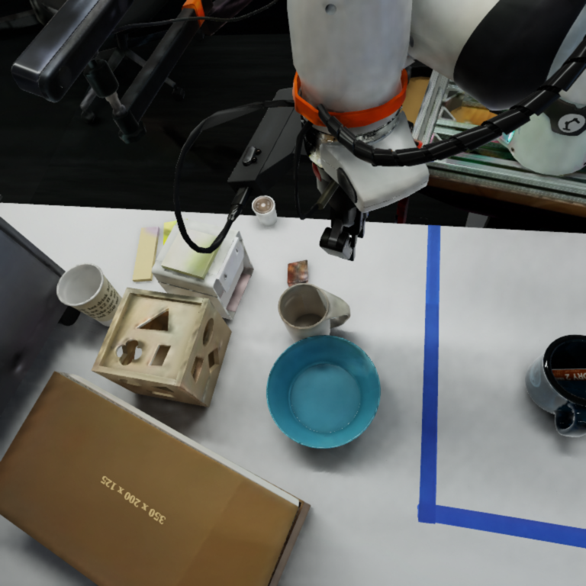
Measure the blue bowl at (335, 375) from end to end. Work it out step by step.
True span ~ 17.7 cm
Edge pixels: (283, 432), (363, 351)
Apparent span = sqrt((363 - 283)**2 + (432 - 351)**2) = 114 px
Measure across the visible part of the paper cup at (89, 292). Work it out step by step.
True span ~ 8.0 cm
Edge pixels: (80, 311), (101, 270)
Apparent span = sqrt((101 - 80)**2 + (311 - 270)**2) = 46 px
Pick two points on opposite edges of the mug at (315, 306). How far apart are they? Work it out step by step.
True span ~ 9.8 cm
Edge pixels: (283, 323), (337, 296)
Apparent span = sqrt((337 - 283)**2 + (323 - 296)**2) = 60 px
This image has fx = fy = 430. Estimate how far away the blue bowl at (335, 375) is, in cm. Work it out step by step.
Distance from the camera = focal length * true span / apparent span = 430 * 17.7 / 114 = 66.8 cm
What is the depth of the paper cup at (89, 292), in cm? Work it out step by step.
Distance from the camera = focal length * true span / apparent span = 430 * 8.0 / 46 = 74.8 cm
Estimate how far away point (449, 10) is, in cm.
29.7
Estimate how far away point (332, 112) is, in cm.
33.6
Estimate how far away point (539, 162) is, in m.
0.778
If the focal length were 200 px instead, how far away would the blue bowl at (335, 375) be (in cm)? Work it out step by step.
Distance from the camera = focal length * true span / apparent span = 200 * 17.7 / 114 = 31.1 cm
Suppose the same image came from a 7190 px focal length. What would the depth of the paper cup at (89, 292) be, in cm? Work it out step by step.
Distance from the camera = focal length * true span / apparent span = 7190 * 8.0 / 46 = 1250.4 cm
